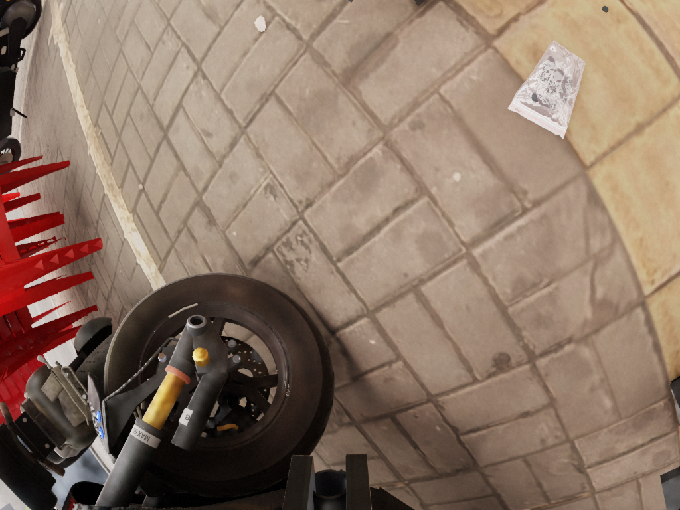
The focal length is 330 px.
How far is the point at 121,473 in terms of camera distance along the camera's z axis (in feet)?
0.965

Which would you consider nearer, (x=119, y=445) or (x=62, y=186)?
(x=119, y=445)

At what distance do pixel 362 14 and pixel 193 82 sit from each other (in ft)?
1.307

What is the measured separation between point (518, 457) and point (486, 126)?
1.901 feet

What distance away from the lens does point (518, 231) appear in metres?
0.397

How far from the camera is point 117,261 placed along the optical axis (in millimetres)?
1046

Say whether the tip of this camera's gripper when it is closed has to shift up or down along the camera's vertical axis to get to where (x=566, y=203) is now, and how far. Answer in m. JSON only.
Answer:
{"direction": "up", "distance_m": 0.139}

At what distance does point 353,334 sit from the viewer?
0.585 metres

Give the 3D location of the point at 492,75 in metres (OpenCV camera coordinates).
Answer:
(0.193, -0.228, 0.351)

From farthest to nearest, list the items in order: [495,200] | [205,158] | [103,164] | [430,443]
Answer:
1. [103,164]
2. [205,158]
3. [430,443]
4. [495,200]

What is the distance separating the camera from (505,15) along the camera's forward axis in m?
0.312

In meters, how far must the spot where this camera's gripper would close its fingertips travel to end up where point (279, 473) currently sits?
0.409

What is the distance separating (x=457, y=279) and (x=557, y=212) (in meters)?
0.171

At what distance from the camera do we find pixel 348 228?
52.5 centimetres

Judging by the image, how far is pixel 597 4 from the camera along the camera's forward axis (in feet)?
0.796

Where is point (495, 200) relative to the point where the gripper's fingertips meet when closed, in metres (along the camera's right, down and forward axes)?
(0.207, -0.145, 0.307)

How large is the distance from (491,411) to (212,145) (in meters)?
0.730

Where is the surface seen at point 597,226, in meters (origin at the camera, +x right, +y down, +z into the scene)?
(0.331, -0.036, 0.339)

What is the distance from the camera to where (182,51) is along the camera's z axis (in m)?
0.591

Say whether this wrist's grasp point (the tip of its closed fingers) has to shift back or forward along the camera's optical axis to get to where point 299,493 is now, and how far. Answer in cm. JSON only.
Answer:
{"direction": "back", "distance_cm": 1.9}

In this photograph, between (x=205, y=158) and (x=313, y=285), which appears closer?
(x=313, y=285)

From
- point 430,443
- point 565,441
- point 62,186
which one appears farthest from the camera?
point 62,186

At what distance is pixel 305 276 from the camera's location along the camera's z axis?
0.599m

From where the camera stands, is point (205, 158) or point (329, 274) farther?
point (205, 158)

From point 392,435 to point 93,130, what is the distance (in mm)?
1322

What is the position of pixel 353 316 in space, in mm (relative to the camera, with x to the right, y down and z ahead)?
(24, 107, 573)

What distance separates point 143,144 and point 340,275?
2.127 feet
